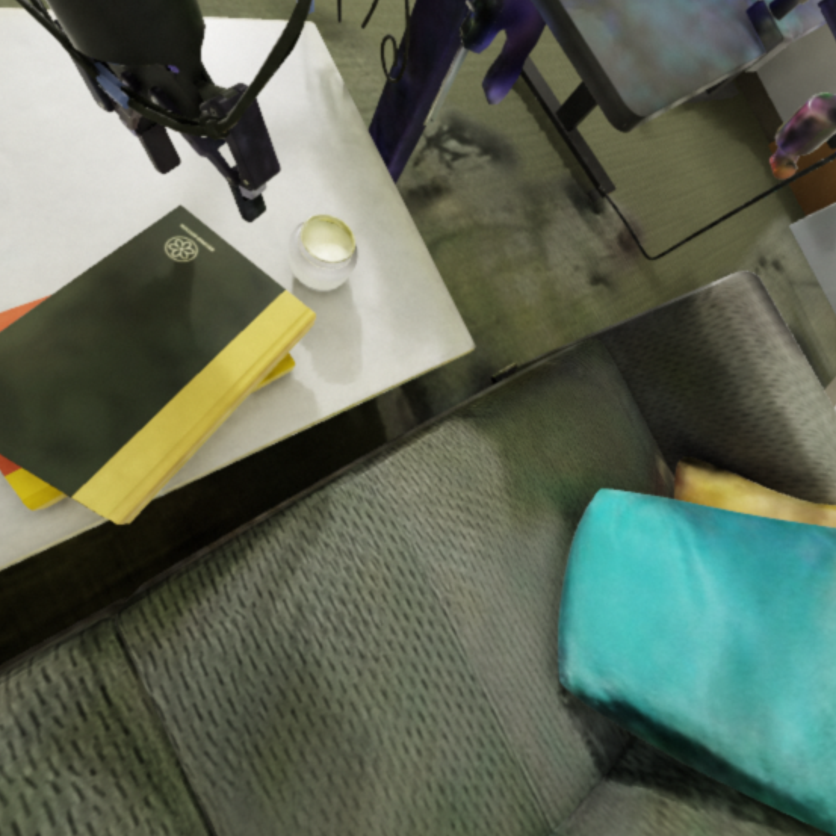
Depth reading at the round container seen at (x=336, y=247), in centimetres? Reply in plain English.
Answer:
I'd estimate 48.2 cm.
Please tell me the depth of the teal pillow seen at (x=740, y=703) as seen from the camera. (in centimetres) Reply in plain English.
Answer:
The teal pillow seen at (x=740, y=703) sits about 43.9 cm away.
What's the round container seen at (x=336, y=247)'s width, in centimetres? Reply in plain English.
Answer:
I'd put it at 7.8 cm.
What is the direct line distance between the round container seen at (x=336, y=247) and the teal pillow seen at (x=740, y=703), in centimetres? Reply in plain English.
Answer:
About 66.9 cm apart.
